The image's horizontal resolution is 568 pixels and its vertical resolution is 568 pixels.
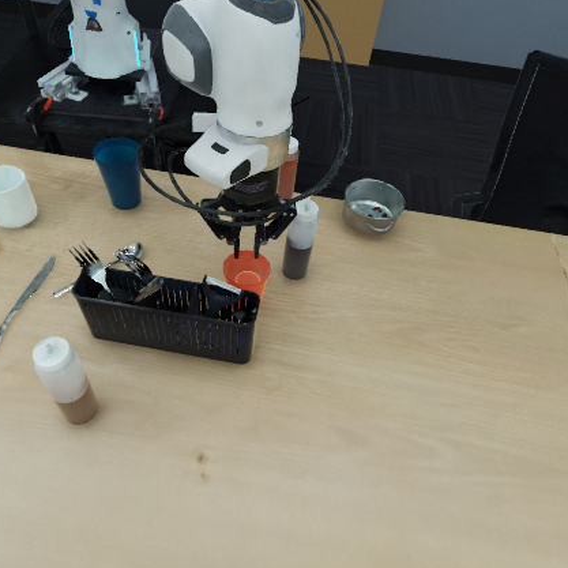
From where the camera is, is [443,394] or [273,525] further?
[443,394]

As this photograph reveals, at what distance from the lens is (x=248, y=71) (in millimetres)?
454

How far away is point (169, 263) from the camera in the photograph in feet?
2.715

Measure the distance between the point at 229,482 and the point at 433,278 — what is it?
0.514m

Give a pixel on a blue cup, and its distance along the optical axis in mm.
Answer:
(116,179), 833 mm

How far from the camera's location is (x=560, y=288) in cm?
88.6

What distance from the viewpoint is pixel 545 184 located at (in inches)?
45.56

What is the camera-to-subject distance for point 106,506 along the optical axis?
1.853 ft

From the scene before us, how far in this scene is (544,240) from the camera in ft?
3.179

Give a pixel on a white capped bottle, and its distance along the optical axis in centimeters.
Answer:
(85, 403), 59.2 centimeters

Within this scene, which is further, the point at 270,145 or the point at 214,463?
the point at 214,463

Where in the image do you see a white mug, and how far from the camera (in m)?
(14, 204), 0.802 m

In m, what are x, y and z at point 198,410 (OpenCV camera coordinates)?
(-0.122, 0.180, 0.656)

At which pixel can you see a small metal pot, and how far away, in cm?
[372, 195], 97.8 cm

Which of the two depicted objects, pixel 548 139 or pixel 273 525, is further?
pixel 548 139

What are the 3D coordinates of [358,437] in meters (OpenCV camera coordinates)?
(0.104, 0.215, 0.656)

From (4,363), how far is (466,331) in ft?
2.401

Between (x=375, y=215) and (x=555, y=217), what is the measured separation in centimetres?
56.6

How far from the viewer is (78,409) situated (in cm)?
58.9

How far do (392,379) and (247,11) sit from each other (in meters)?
0.537

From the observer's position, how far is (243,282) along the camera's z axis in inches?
30.43
